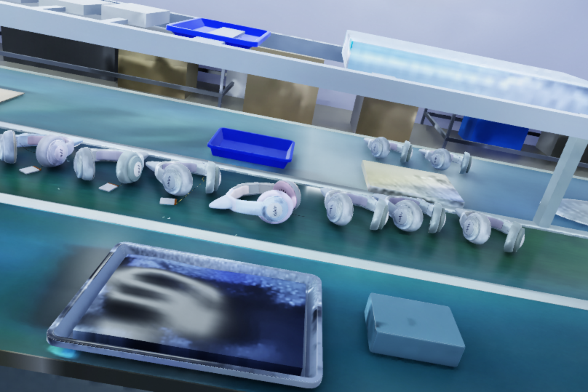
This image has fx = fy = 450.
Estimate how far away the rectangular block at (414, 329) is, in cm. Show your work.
Actual size ~ 17.4 cm
Opposite edges: (365, 321), (461, 338)
Apparent size = sqrt((461 - 365)**2 + (338 - 321)**2) = 97 px
Depth = focal length * actual size / apparent size = 450 * 17.4 / 97 = 80.7 cm
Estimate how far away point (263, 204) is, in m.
1.129
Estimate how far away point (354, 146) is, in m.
1.897
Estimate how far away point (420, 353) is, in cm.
79.6
